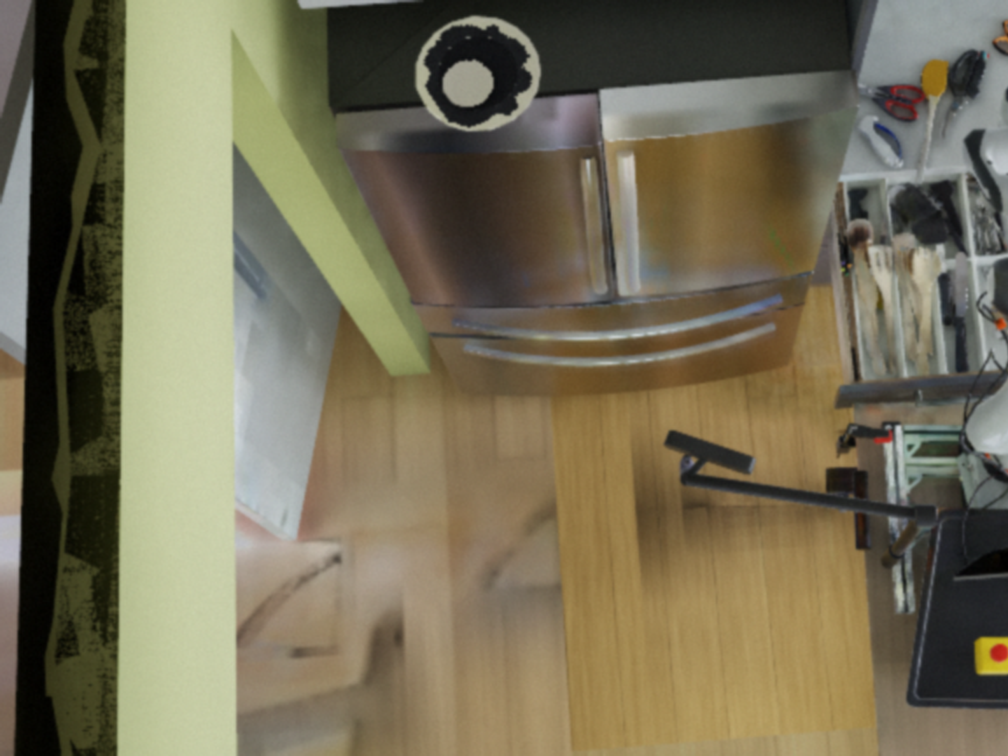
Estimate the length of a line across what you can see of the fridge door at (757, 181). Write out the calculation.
Real size ≈ 44.5 cm
Edges: (609, 193), (839, 175)
Size in the image = √((839 − 609)² + (193 − 175)²) = 231 px
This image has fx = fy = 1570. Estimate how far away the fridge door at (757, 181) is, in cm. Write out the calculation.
Depth = focal length × real size ÷ size in the image = 1570 × 44.5 ÷ 231 = 302.4 cm
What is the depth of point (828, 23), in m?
2.752
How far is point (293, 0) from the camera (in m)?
2.896
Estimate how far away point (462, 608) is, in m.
4.229
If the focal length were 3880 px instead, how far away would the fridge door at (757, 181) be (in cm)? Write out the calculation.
Depth = focal length × real size ÷ size in the image = 3880 × 44.5 ÷ 231 = 747.4 cm
